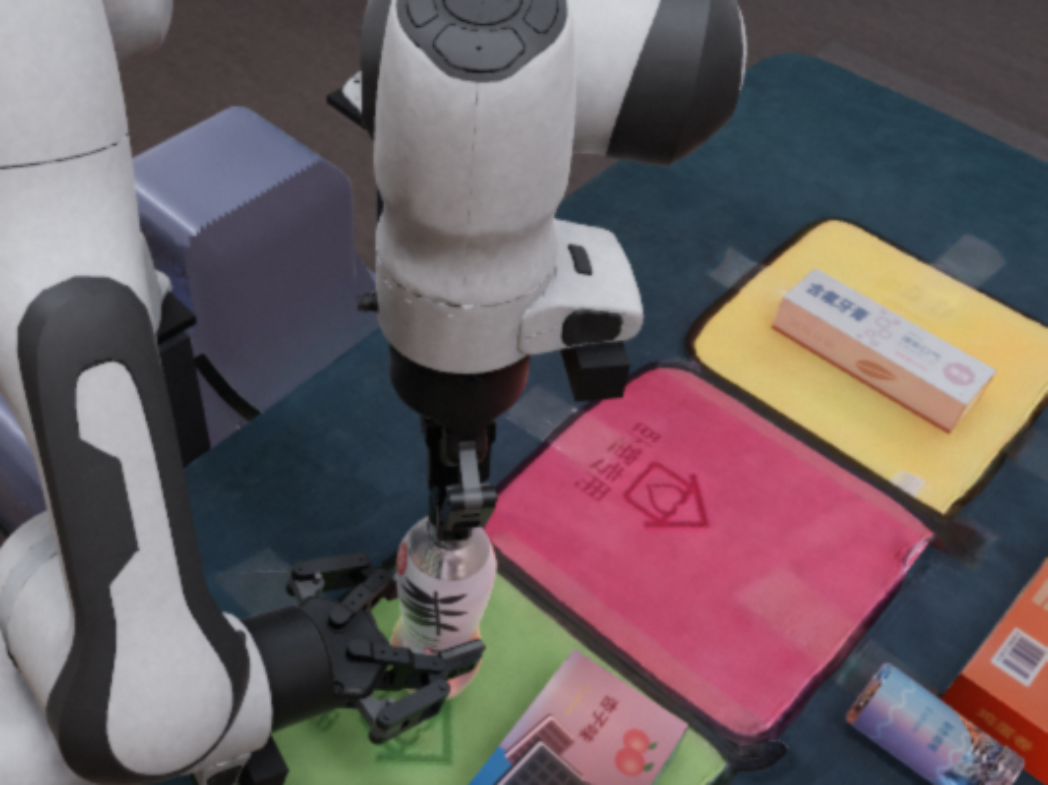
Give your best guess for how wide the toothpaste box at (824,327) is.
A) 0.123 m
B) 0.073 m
B
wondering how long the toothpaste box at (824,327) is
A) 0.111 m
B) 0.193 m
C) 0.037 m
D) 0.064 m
B
